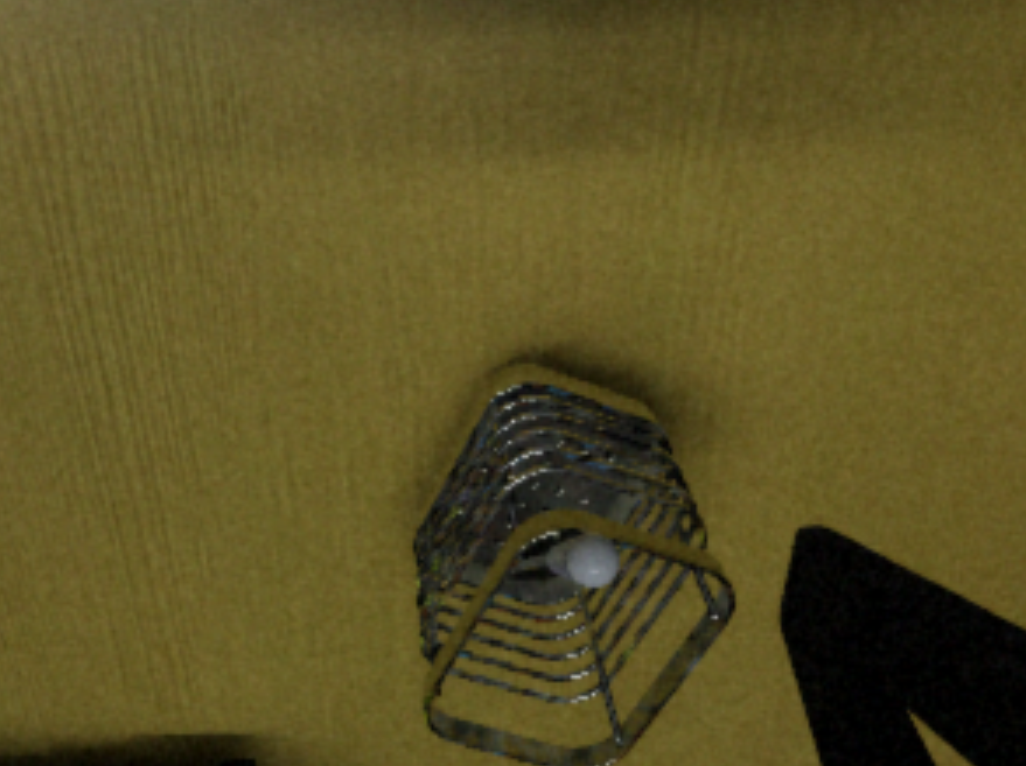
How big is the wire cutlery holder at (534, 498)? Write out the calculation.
Actual size ≈ 13.4 cm
Edge pixels: (510, 758), (630, 399)
Size in pixels = √((630 - 510)² + (758 - 399)²) = 379 px
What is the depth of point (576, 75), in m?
0.341
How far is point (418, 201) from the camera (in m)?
0.362
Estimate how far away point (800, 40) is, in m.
0.337
